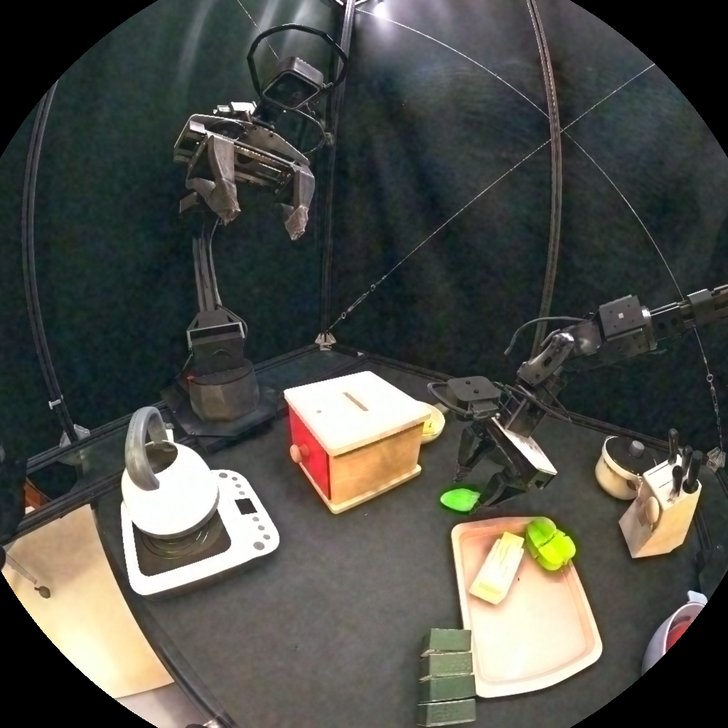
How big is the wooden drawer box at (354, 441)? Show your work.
Actual span ≈ 17.4 cm
Edges: (291, 456), (423, 426)
Span in pixels = √((423 − 291)² + (456 − 426)²) = 135 px
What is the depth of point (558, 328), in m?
0.515
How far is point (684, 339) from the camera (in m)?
0.330
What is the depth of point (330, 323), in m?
0.886
